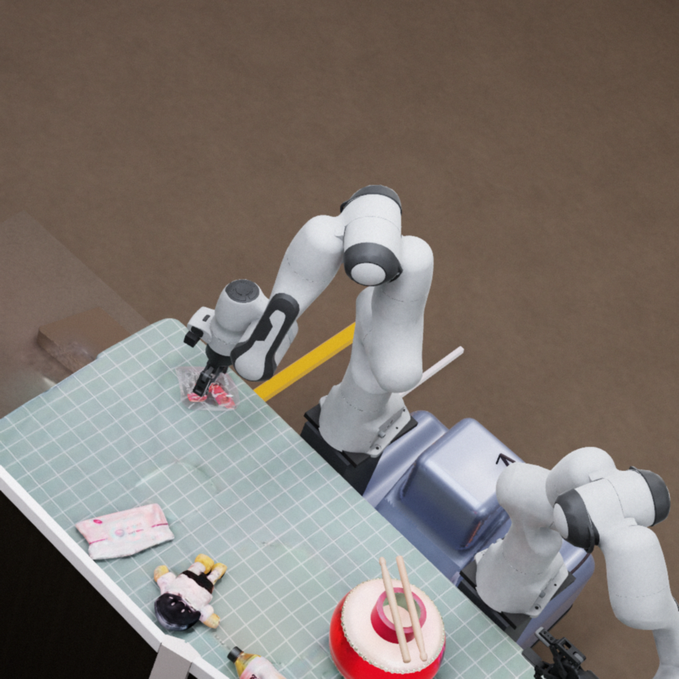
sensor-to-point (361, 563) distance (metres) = 3.9
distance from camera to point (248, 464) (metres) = 4.0
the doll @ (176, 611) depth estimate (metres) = 3.7
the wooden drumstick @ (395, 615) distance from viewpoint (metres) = 3.7
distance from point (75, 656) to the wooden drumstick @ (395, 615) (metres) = 1.0
